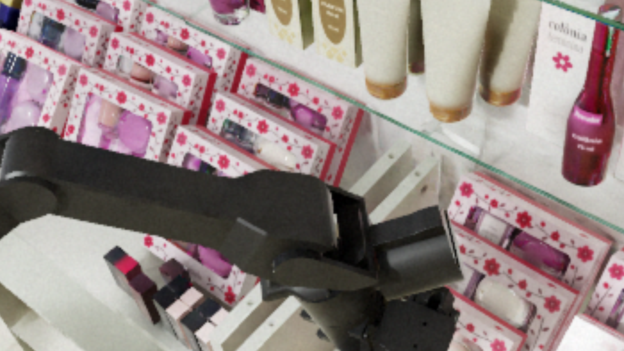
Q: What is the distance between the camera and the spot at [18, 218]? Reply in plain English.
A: Roughly 53.6 centimetres.
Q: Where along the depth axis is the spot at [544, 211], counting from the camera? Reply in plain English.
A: Depth: 94.4 centimetres.
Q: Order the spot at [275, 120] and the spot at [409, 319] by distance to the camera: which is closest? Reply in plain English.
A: The spot at [409, 319] is nearer.
